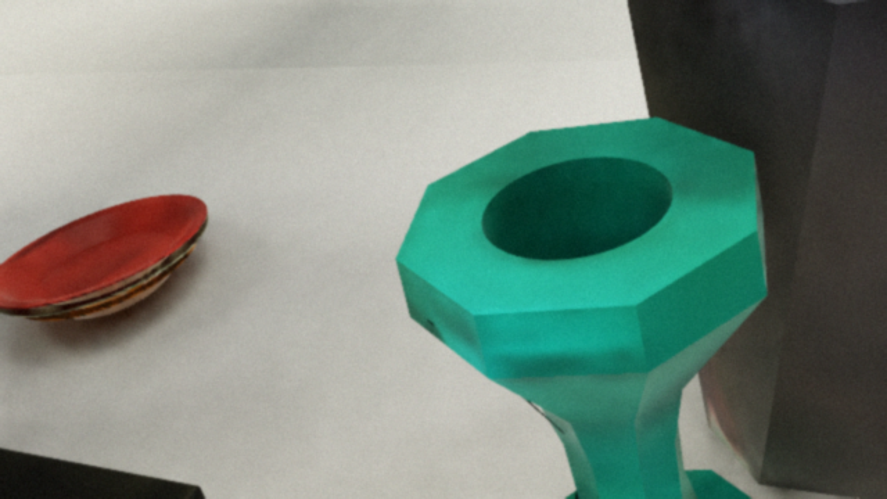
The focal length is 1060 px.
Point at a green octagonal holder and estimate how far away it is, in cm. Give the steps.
Location: (545, 295)
Opposite edges: (407, 308), (755, 308)
Size in the image = 755 - 407 = 348 px
Actual size ≈ 11.9 cm
Distance = focal length · actual size / size in the image = 1060 · 11.9 / 348 = 36.2 cm
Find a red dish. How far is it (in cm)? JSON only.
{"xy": [64, 269], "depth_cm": 85.2}
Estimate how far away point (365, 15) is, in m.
1.28
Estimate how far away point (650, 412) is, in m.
0.40
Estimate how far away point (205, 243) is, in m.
0.88
